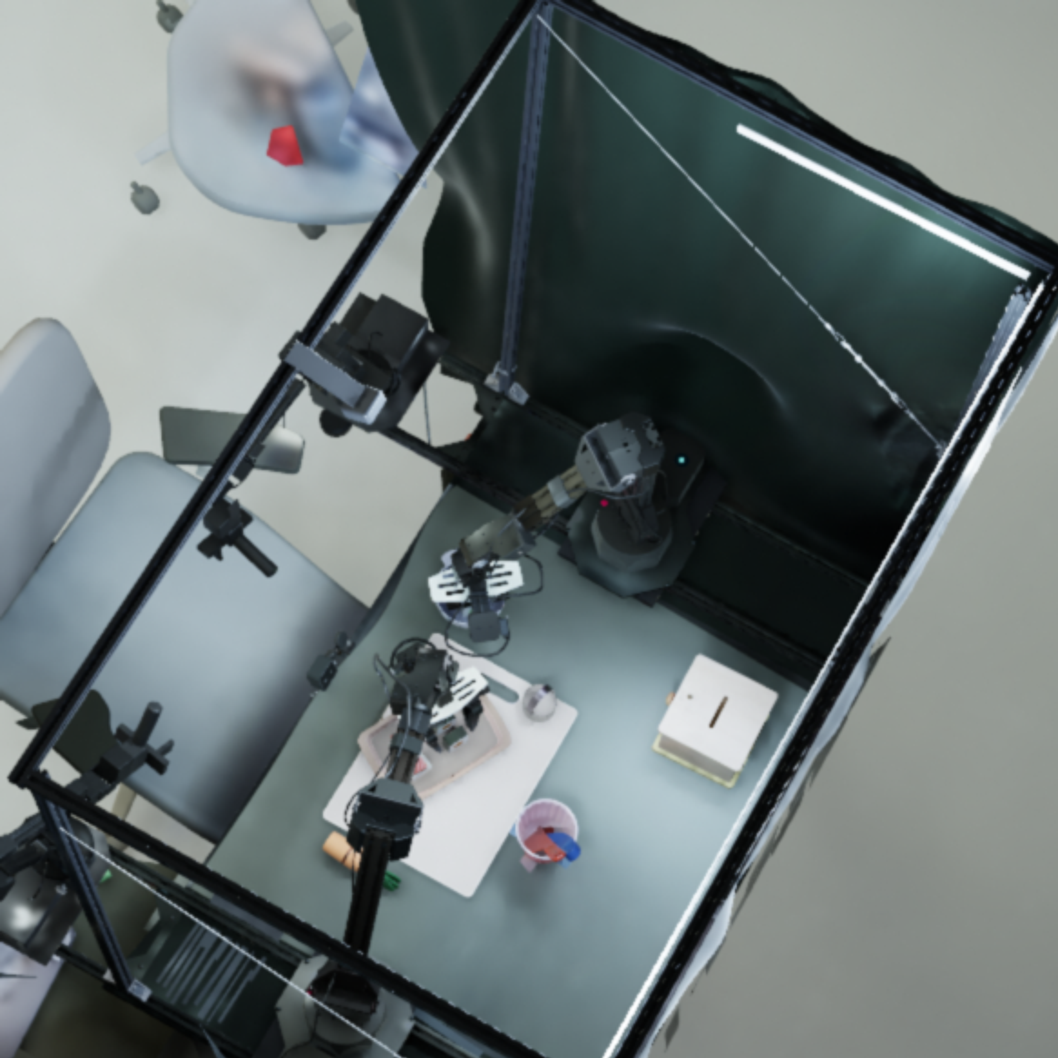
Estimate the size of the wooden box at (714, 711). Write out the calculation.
Physical size ≈ 18.3 cm
Opposite edges: (687, 767), (735, 671)
Size in the image = sqrt((735 - 687)^2 + (767 - 671)^2) = 107 px
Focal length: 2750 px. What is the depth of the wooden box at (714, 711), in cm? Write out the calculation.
Distance = focal length * physical size / size in the image = 2750 * 18.3 / 107 = 470.3 cm
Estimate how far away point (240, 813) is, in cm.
444.5
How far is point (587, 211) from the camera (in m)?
3.996
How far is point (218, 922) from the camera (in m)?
4.382
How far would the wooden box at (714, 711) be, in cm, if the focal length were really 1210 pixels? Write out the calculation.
Distance = focal length * physical size / size in the image = 1210 * 18.3 / 107 = 206.9 cm
